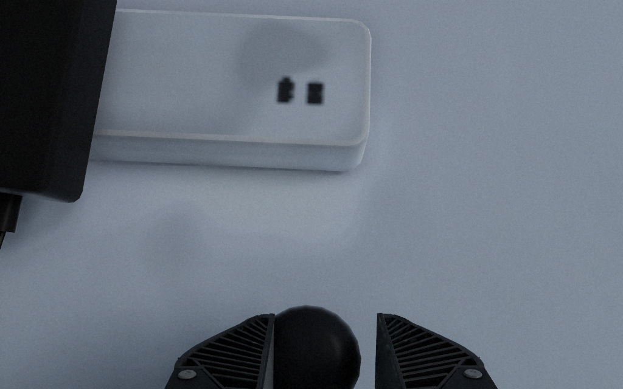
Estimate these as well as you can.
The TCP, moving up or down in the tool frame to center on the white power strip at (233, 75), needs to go 93 mm up.
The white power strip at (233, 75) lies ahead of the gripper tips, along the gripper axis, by 73 mm.
